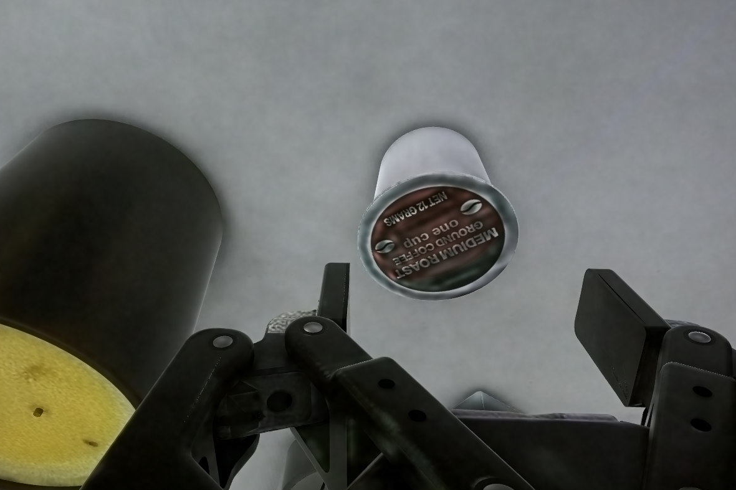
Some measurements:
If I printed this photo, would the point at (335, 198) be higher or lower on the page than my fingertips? higher
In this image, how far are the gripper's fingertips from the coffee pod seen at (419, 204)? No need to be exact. 1 inch
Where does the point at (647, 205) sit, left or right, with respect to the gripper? right
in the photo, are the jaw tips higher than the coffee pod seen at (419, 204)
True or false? false
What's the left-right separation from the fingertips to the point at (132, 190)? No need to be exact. left: 4 inches
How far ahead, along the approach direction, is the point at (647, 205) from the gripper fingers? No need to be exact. 2 inches
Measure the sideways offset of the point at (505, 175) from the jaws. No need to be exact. right: 1 inch
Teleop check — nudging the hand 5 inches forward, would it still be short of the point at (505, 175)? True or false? false
